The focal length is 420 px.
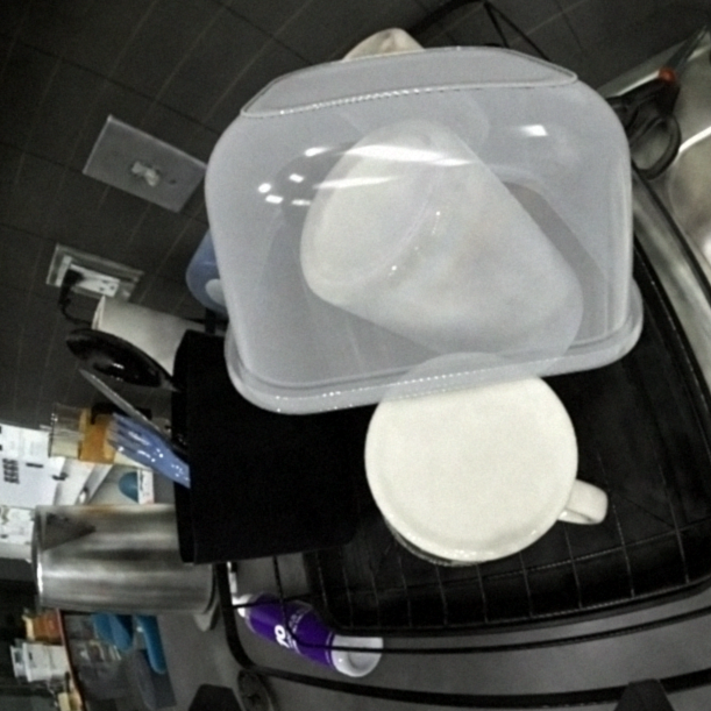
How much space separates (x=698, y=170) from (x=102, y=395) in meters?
0.835

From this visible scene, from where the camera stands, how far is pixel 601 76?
0.261 meters

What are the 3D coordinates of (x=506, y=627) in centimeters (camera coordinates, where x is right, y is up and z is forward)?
(7.5, -14.2, 17.8)

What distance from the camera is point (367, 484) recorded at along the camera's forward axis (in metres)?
0.318

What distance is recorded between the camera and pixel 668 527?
0.525 ft

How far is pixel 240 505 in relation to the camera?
0.230m

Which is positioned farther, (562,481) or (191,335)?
(191,335)

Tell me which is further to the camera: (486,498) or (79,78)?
(79,78)

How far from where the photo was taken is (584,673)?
176 millimetres

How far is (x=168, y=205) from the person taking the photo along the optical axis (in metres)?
0.374

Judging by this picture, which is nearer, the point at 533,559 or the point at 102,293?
the point at 533,559

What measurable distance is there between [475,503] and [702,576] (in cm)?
11.9

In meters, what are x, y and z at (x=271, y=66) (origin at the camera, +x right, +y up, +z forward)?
(-0.075, 0.231, 0.285)

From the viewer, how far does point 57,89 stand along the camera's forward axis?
24.2 cm

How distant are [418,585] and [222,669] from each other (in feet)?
1.393

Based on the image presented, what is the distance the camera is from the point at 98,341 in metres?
0.250

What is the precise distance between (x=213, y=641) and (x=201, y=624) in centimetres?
3.3

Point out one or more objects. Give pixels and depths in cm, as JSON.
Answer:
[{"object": "silver electric kettle", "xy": [148, 578], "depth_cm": 40.0}, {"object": "white mug", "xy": [511, 438], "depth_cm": 13.3}, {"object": "serving spoon", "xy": [118, 357], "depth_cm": 26.3}, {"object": "translucent plastic container", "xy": [434, 171], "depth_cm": 9.9}, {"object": "black dish rack", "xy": [523, 702], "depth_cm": 9.9}]
